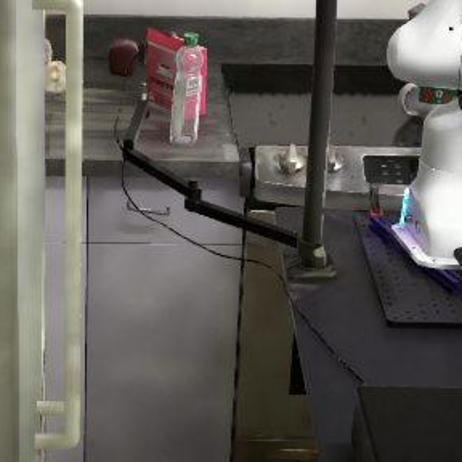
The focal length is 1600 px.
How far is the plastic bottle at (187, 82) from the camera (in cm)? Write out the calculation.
Real size ~ 20.4 cm
Edges: (182, 145), (190, 48)
Apparent size = sqrt((190 - 182)**2 + (145 - 48)**2) = 97 px
Depth = focal length * real size / apparent size = 1600 * 20.4 / 97 = 336.5 cm
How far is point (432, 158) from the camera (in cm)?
281.6
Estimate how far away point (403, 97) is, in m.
3.41
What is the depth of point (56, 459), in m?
3.55
